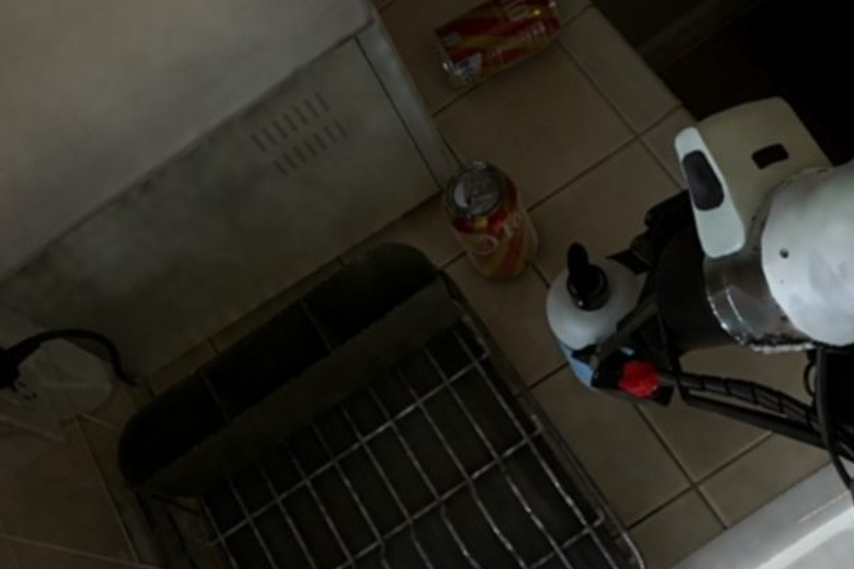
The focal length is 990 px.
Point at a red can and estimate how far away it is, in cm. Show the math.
Location: (480, 214)
Edge pixels: (457, 236), (522, 203)
Size in the image = sqrt((522 - 457)^2 + (236 - 203)^2) = 73 px
True size: about 6.3 cm
Distance from the camera = focal length * true size / size in the image = 990 * 6.3 / 73 = 85.4 cm
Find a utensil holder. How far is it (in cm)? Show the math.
Location: (196, 421)
Edge pixels: (125, 484), (435, 269)
Size in the image = sqrt((435 - 125)^2 + (484 - 269)^2) = 377 px
True size: about 30.9 cm
Distance from the camera = focal length * true size / size in the image = 990 * 30.9 / 377 = 81.1 cm
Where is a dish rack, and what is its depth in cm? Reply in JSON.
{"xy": [323, 565], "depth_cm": 86.8}
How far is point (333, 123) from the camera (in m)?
0.814
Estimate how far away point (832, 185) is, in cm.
44.1
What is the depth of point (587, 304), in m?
0.600
